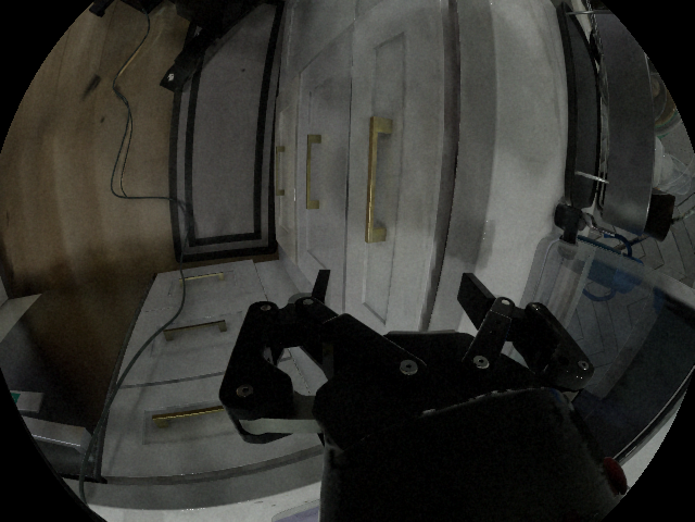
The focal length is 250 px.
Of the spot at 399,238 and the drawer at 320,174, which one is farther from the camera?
It would be the drawer at 320,174.
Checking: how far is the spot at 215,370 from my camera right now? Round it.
Approximately 15 in.
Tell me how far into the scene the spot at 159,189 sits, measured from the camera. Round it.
Estimated at 29 in.
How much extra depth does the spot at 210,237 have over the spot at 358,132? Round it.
23 in, approximately.
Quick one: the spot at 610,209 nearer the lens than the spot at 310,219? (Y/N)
Y
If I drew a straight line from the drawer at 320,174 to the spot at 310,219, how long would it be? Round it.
Around 5 in.
